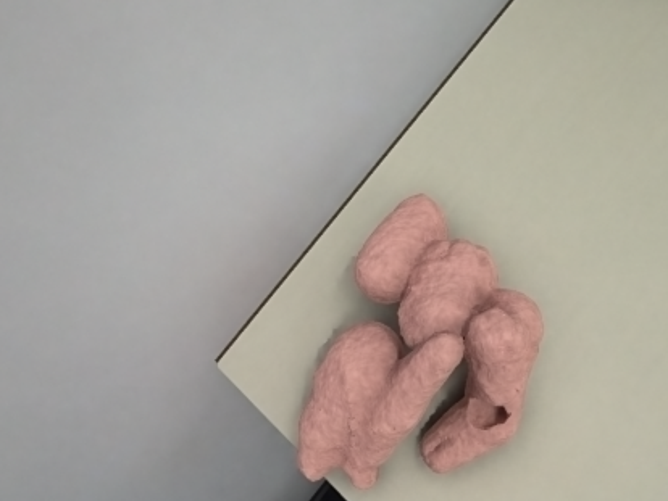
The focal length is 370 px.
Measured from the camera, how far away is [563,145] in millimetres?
202

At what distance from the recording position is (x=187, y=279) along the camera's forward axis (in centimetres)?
19.2

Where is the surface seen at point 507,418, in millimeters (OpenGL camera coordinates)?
(75, -72, -134)

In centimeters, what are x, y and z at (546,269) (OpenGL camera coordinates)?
(11.3, -1.3, -17.8)

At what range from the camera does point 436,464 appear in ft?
0.476

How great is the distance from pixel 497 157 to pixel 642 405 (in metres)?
0.148

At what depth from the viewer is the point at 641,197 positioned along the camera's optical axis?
0.176m

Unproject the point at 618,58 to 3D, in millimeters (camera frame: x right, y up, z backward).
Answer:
(167, 104, -211)

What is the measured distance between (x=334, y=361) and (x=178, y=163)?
3.91 inches

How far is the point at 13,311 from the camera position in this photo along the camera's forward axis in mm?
143

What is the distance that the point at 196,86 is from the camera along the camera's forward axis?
0.494ft

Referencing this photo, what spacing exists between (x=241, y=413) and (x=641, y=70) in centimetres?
36.4

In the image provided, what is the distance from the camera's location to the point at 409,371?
12.7cm

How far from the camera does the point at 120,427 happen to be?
21.1 centimetres

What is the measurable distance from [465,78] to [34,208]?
0.748ft

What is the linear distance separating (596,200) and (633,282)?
4.7 centimetres

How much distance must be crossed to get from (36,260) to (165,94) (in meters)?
0.072

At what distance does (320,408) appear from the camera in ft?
0.498
